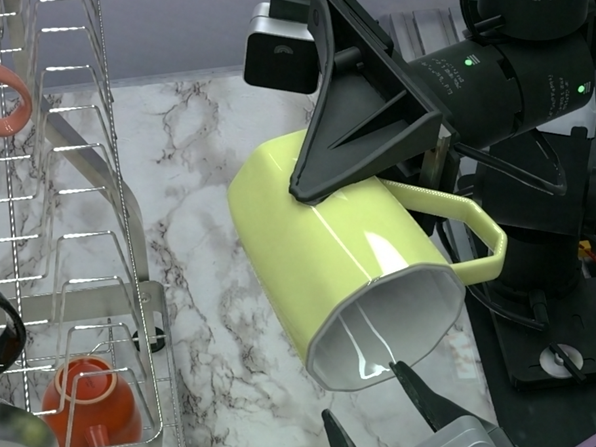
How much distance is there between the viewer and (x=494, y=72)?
105.4 centimetres

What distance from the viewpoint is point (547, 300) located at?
1.432 metres

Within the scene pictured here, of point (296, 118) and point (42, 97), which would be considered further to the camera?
point (296, 118)

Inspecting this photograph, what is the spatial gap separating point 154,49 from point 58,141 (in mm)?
417

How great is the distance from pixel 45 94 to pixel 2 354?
693 millimetres

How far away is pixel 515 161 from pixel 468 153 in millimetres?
296

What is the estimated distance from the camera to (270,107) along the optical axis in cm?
159.3

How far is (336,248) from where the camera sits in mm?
943

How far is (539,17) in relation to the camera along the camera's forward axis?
104.0cm

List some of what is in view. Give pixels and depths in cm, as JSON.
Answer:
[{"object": "light green cup", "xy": [337, 294], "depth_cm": 93.2}]

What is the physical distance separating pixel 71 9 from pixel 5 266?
24.8cm

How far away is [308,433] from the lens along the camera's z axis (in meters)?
1.371

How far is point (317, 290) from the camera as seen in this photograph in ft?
3.086

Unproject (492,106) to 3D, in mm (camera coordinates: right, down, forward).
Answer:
(100, -60, 1052)

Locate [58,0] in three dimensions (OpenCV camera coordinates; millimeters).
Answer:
(-124, -116, 1069)

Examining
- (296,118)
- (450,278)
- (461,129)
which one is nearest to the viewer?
(450,278)

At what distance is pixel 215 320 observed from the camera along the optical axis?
4.728ft

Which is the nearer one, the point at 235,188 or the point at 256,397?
the point at 235,188
